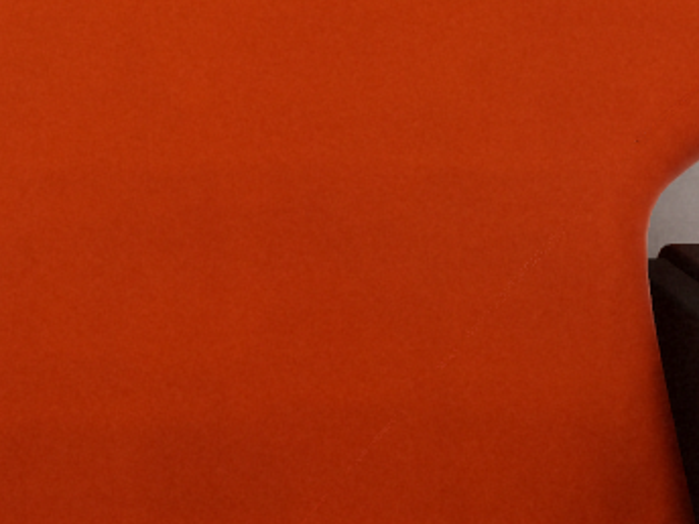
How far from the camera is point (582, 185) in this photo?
0.204ft

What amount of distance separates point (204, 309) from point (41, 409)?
0.036ft

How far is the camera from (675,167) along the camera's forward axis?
65 mm

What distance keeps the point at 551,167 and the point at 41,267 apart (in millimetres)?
32

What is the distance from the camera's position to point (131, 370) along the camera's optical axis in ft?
0.182

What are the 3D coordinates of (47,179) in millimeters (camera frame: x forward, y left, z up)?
(57, 19, 5)

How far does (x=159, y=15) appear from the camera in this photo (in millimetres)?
60

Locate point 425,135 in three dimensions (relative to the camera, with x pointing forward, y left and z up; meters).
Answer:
(0.061, -0.004, 0.008)

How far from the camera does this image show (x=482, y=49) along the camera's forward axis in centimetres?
6.3

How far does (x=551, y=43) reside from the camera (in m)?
0.064

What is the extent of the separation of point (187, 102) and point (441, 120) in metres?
0.016

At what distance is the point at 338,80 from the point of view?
0.061 metres

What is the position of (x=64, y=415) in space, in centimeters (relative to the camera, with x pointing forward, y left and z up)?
(5.4, 1.7, -0.9)

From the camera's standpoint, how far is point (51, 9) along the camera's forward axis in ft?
0.194

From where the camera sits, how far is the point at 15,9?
0.192 ft
